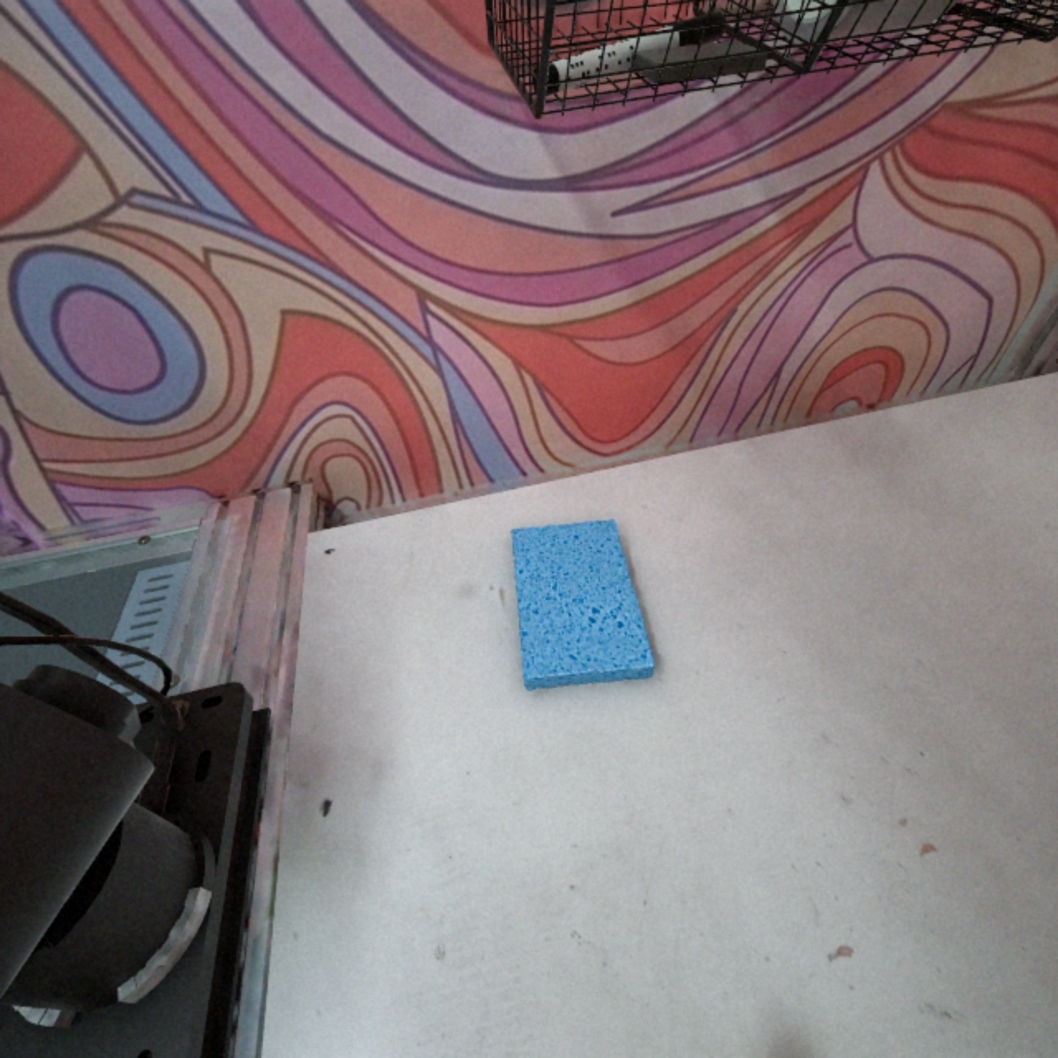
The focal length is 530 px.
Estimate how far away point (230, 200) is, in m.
0.32
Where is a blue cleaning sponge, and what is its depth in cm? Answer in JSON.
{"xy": [577, 584], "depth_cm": 34.0}
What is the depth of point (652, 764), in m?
0.27
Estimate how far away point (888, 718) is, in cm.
28.1
